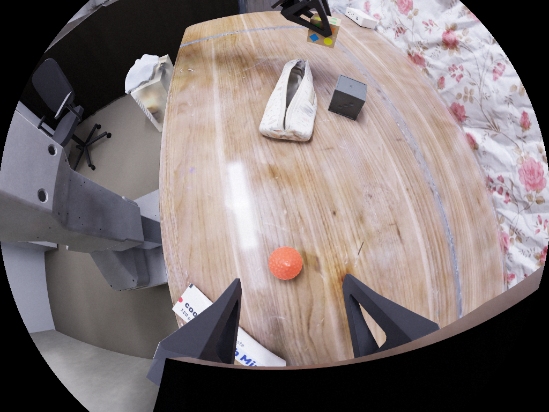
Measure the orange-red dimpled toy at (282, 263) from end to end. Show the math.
Real size ≈ 3.8 cm
Opposite edges: (268, 263), (302, 263)
Size in pixels = 302 - 268 = 34 px
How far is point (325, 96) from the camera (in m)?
0.318
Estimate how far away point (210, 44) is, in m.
0.386
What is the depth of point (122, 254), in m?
0.670
